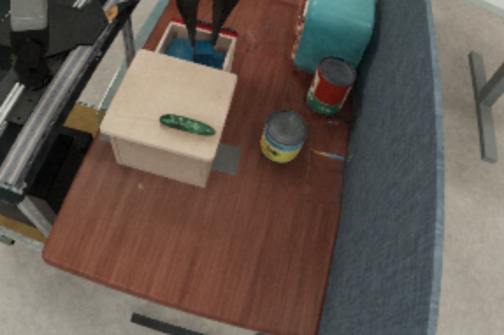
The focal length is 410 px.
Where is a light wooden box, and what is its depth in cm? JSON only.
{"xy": [185, 86], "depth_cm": 57.0}
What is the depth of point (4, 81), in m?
0.68
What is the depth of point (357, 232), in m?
0.50
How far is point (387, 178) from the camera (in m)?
0.45
